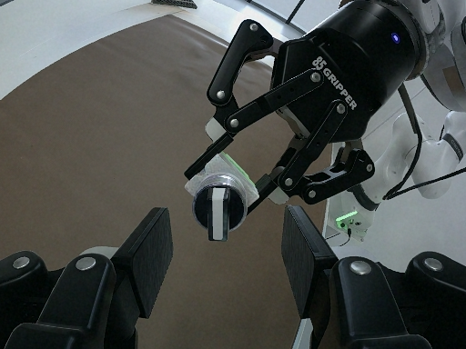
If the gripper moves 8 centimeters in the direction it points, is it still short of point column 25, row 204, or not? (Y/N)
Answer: Y
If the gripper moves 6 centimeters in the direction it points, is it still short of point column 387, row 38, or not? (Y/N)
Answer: N
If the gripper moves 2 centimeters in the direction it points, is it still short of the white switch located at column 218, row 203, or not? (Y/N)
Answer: N
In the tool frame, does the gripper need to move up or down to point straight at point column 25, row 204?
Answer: Down
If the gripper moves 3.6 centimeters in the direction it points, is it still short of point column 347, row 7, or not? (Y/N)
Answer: Y
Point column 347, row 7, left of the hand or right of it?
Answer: Right
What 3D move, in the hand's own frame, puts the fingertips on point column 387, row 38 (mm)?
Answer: Right 96 millimeters, up 100 millimeters, forward 31 millimeters
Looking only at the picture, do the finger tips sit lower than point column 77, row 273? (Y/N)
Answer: N
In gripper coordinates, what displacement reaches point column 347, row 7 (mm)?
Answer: Right 81 millimeters, up 128 millimeters, forward 52 millimeters
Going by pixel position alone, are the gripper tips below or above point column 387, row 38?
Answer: Below
